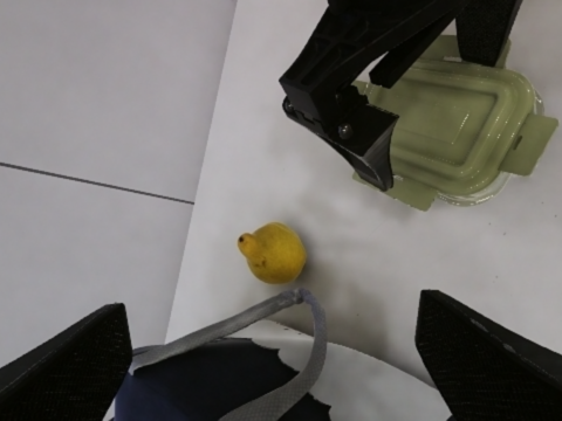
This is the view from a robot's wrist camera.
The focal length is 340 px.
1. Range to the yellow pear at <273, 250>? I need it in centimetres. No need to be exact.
It's 37 centimetres away.
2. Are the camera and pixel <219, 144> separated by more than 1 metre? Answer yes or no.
No
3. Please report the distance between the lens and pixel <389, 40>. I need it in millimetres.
The depth is 123 millimetres.
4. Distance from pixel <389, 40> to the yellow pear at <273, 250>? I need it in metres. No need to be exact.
Best guess: 0.27 metres.
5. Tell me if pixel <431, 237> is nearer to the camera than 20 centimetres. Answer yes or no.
No
